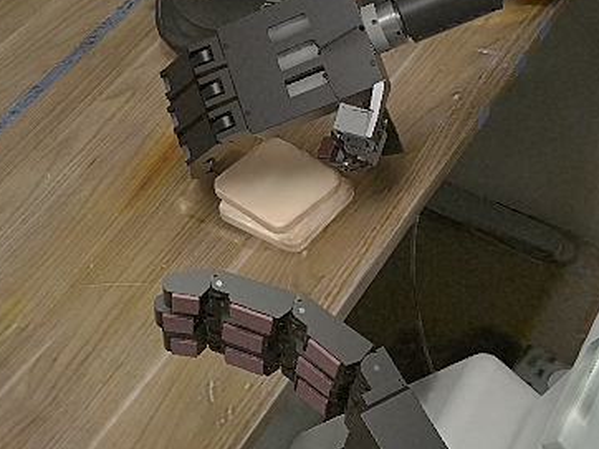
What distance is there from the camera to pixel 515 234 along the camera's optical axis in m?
2.163

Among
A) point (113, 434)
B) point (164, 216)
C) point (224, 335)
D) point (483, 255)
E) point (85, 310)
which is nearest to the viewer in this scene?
point (224, 335)

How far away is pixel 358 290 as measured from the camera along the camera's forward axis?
1048mm

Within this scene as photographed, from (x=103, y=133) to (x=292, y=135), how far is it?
0.694ft

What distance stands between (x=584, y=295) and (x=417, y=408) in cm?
148.3

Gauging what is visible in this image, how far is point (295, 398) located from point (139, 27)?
0.843 meters

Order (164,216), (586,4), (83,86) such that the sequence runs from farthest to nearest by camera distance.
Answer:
1. (586,4)
2. (83,86)
3. (164,216)

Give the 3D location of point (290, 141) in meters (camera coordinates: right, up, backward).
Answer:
(-0.010, 0.090, -1.175)

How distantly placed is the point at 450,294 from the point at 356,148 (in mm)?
1168

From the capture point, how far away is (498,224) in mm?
2182

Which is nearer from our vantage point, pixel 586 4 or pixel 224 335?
pixel 224 335

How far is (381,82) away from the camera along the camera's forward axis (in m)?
0.940

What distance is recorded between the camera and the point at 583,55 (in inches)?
74.08

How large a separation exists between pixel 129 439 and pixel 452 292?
49.39 inches

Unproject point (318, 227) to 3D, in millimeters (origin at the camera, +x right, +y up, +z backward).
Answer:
(19, -3, -1077)

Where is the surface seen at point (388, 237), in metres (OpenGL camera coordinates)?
(0.087, -0.013, -1.077)

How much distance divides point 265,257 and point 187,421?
0.192 m

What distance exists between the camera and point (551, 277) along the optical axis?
2.126 metres

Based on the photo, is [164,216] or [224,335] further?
[164,216]

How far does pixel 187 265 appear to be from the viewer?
1069 millimetres

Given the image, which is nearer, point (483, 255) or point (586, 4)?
point (586, 4)

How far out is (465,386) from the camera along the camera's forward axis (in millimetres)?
1435

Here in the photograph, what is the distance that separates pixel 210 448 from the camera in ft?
3.064
